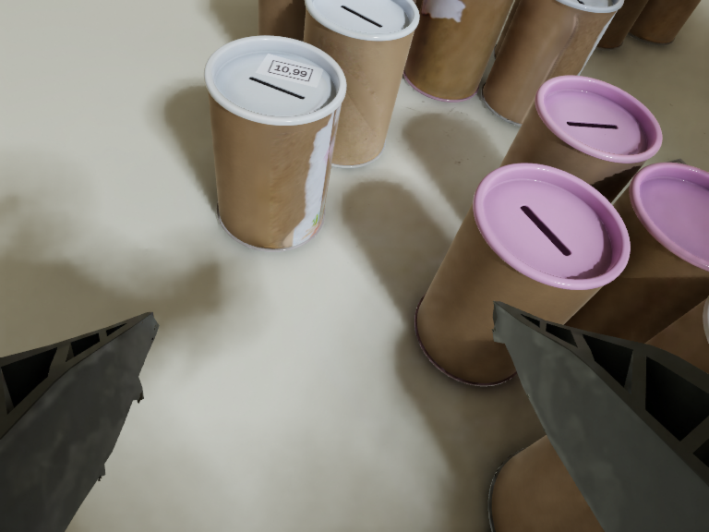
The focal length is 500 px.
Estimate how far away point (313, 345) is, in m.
0.289
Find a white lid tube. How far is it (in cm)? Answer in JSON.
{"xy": [265, 175], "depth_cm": 26.7}
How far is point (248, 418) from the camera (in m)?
0.259
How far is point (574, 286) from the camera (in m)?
0.204
